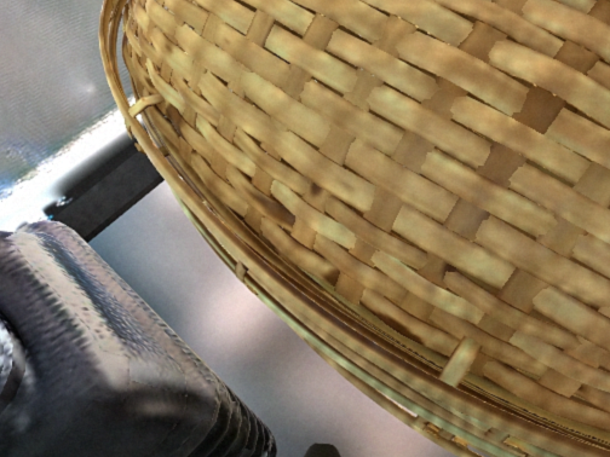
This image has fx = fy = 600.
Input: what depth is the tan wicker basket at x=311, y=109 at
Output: about 9.1 centimetres
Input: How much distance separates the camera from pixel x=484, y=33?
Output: about 8.0 centimetres
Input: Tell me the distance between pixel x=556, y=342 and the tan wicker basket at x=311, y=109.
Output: about 4.8 centimetres
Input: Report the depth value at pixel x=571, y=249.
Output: about 7.5 centimetres
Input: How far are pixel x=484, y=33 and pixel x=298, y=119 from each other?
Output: about 2.9 centimetres
